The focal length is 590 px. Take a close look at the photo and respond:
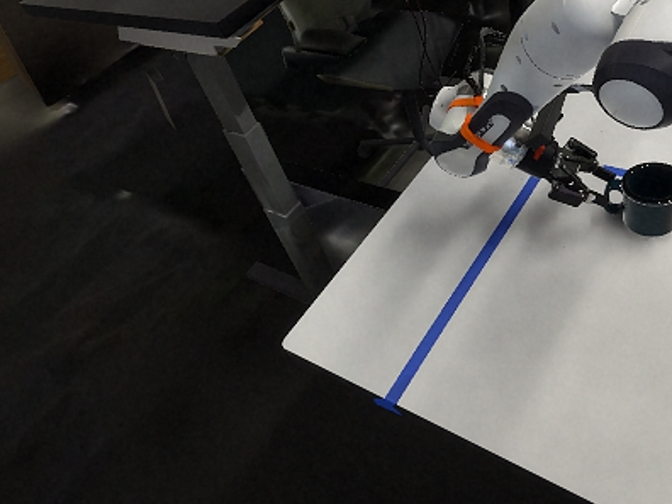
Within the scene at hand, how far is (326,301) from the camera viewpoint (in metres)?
1.134

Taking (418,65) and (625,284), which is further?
(418,65)

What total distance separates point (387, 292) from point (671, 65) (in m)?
0.674

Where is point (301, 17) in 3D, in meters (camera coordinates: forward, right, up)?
(2.020, -0.118, 0.812)

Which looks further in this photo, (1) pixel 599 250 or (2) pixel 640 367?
(1) pixel 599 250

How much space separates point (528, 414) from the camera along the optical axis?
85.9 centimetres

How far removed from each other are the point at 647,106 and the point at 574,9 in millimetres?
140

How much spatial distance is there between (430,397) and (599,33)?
1.932 ft

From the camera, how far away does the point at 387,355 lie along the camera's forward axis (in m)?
1.008

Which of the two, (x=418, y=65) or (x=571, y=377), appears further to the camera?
(x=418, y=65)

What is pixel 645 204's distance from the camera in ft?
3.058

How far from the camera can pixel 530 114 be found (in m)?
0.749

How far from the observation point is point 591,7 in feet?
1.927

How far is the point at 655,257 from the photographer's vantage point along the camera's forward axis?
960 mm

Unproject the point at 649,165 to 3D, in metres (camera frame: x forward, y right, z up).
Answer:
(0.978, 0.553, 0.152)

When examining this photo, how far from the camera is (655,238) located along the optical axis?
3.228ft

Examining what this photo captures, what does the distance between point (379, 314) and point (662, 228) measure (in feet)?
1.710
